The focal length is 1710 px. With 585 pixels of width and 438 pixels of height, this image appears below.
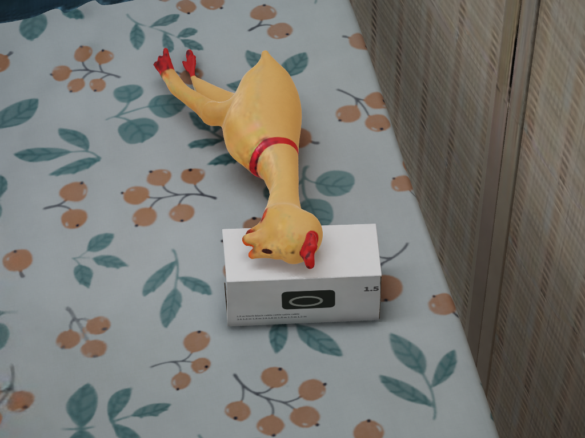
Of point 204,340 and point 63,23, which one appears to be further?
point 63,23

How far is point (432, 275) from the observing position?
1466 millimetres

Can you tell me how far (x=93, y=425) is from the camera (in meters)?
1.377

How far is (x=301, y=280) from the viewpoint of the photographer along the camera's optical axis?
139.0 centimetres

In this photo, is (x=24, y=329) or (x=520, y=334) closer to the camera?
(x=24, y=329)

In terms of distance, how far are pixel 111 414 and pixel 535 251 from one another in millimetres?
495

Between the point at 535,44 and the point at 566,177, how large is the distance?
0.123 meters

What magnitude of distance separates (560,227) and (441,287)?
0.182 meters

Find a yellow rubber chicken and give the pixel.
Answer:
[251,128]

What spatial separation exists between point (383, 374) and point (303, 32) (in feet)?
1.316

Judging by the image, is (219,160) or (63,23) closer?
(219,160)

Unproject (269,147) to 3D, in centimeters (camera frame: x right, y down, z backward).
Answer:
(-2.0, -6.2, -147.1)

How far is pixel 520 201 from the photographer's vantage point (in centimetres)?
166.7

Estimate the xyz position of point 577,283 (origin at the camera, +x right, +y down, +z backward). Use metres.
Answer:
(0.264, 0.060, -1.584)

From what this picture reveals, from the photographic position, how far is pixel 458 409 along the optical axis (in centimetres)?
138.1

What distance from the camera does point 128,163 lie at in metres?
1.551

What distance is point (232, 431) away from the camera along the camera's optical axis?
1371 mm

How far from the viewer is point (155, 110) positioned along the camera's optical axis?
1591 mm
